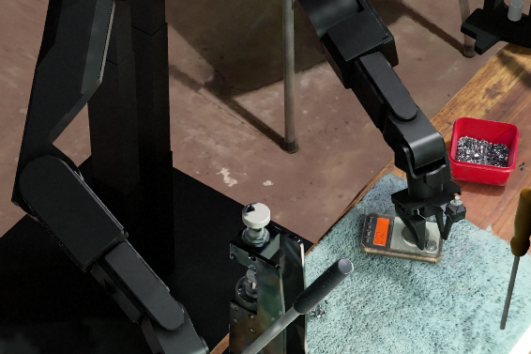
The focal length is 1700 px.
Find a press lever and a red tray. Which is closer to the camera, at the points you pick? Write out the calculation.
Press lever: pixel (327, 284), depth ≈ 234.4 cm
Red tray: pixel (490, 129), depth ≈ 304.8 cm
Compare the depths: 234.4 < 304.8
Answer: press lever
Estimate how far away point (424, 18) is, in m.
4.42
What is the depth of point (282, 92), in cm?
420.5
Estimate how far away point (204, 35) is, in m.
4.32
